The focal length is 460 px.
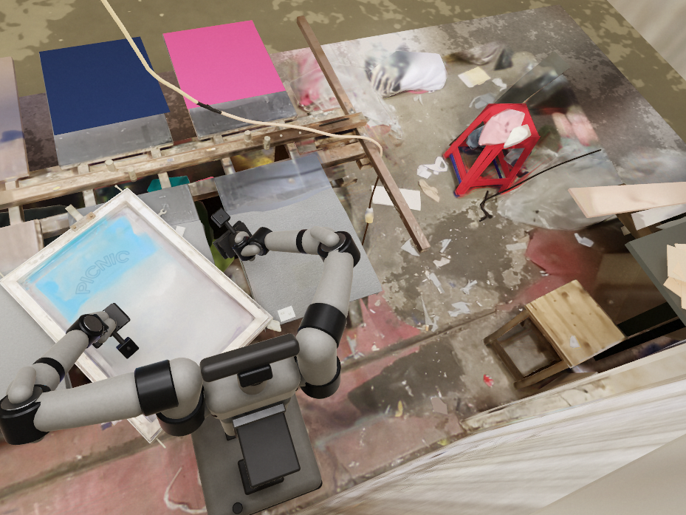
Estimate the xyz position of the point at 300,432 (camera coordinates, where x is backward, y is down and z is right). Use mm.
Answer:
(-1982, 748, -187)

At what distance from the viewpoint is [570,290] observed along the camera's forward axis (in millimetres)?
2175

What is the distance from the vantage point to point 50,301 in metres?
1.35

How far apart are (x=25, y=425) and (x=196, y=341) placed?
0.64m

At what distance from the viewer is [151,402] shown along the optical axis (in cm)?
78.6

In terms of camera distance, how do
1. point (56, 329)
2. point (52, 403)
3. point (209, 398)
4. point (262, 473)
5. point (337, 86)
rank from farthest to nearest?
point (337, 86) → point (56, 329) → point (262, 473) → point (209, 398) → point (52, 403)

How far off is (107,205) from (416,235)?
42.63 inches

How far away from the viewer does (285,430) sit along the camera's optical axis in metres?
1.01

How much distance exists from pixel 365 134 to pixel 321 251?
954mm

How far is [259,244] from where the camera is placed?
1.25 m

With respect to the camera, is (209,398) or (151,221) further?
(151,221)

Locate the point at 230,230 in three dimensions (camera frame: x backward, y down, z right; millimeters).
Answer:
(-1354, -79, -338)

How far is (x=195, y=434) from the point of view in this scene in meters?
1.91

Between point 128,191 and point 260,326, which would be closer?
point 260,326

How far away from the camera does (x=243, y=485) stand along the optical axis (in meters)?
1.78

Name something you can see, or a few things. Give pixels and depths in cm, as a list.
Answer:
- wooden stool (593, 338): 207.9 cm
- red stool (503, 117): 262.7 cm

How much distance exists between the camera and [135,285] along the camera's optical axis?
4.647 ft

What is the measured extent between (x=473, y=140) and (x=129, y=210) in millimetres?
2085
